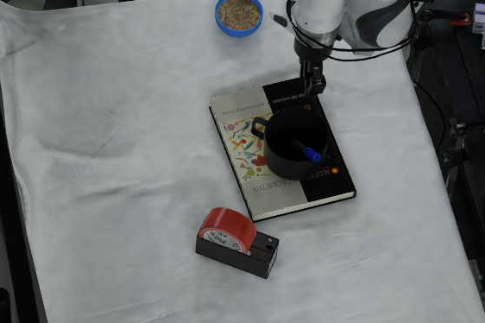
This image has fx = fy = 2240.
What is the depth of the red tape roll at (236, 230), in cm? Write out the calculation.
Actual size ≈ 9.9 cm
Edge pixels: (205, 219), (254, 237)
Size in the image = √((254 − 205)² + (237 − 219)²) = 52 px
Depth = focal length × actual size ÷ size in the image = 2240 × 9.9 ÷ 52 = 426.5 cm
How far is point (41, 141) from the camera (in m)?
4.397
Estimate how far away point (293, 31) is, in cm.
410.3
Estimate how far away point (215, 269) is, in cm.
428.0
